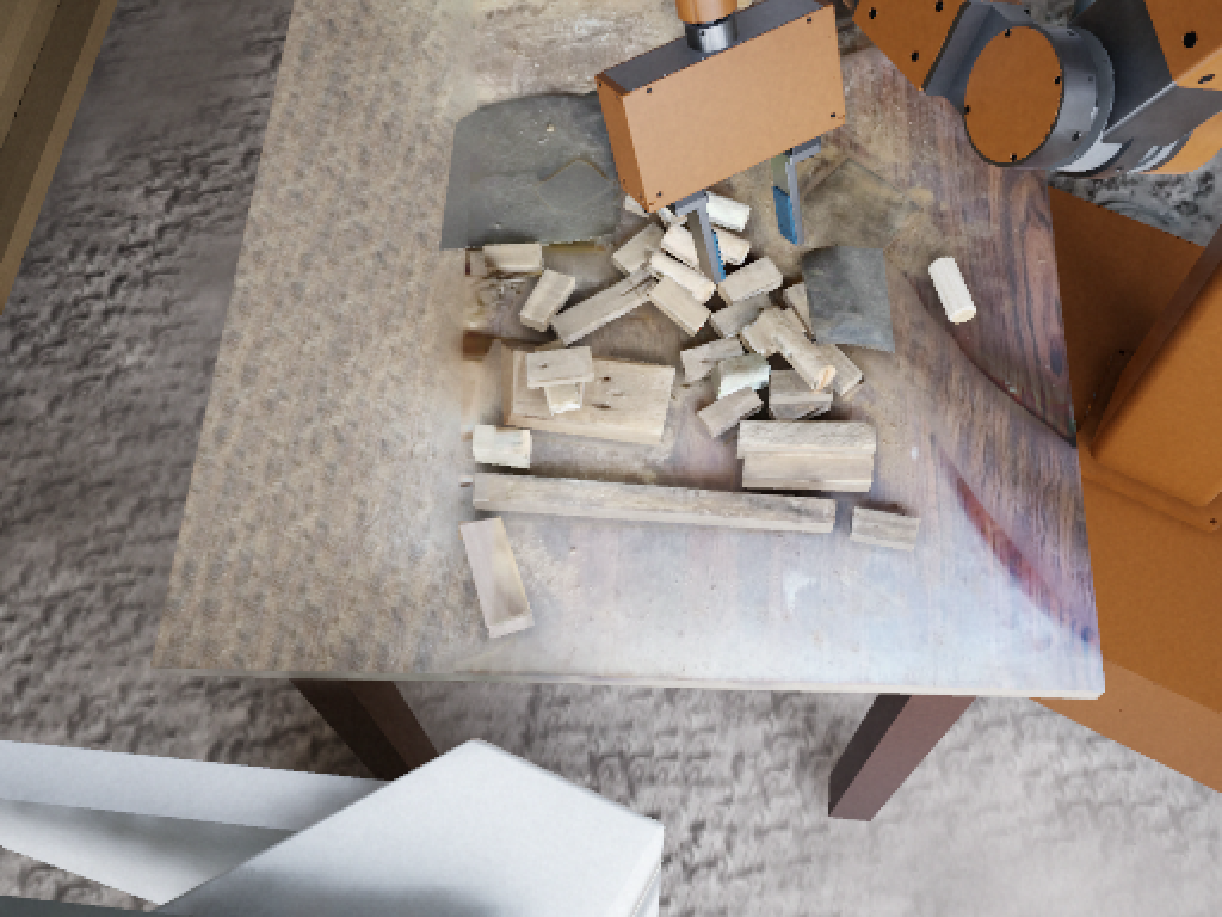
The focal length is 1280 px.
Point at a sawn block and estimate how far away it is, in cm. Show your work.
Position in the image: (769, 440)
Endpoints: (738, 439), (875, 439)
Apparent size = 875 - 738 = 137 px
Actual size: about 9.9 cm
Distance from the camera = focal length * actual size / apparent size = 1280 * 9.9 / 137 = 92.5 cm
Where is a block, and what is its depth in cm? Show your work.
Position in the image: (741, 282)
Endpoints: (720, 297), (777, 268)
Apparent size = sqrt((777 - 720)^2 + (297 - 268)^2) = 64 px
Actual size: about 5.0 cm
Distance from the camera = focal length * actual size / apparent size = 1280 * 5.0 / 64 = 100.0 cm
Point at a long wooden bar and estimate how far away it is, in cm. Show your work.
Position in the image: (569, 505)
Endpoints: (473, 490), (835, 515)
Apparent size = sqrt((835 - 473)^2 + (515 - 490)^2) = 363 px
Actual size: about 25.8 cm
Distance from the camera = focal length * actual size / apparent size = 1280 * 25.8 / 363 = 91.0 cm
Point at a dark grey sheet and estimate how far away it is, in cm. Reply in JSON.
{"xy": [535, 158], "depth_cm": 106.8}
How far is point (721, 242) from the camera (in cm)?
100.5
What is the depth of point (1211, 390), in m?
1.25
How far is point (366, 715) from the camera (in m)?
1.15
